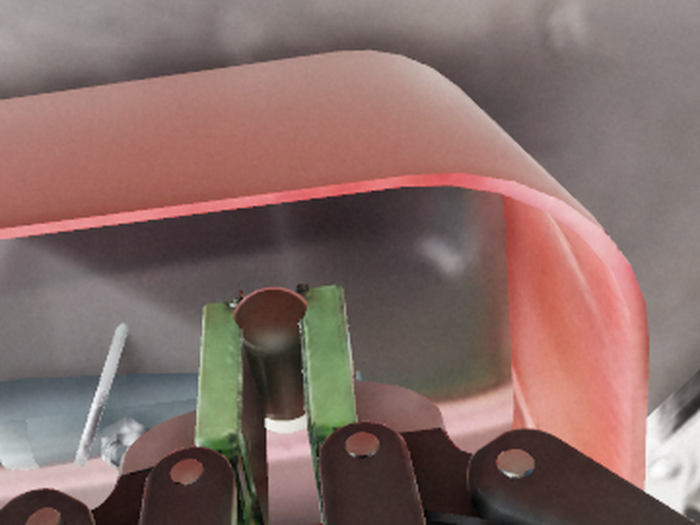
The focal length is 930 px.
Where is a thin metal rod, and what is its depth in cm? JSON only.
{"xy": [80, 455], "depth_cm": 19.3}
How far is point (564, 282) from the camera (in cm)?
16.1
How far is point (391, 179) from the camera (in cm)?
12.4
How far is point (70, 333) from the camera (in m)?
0.196
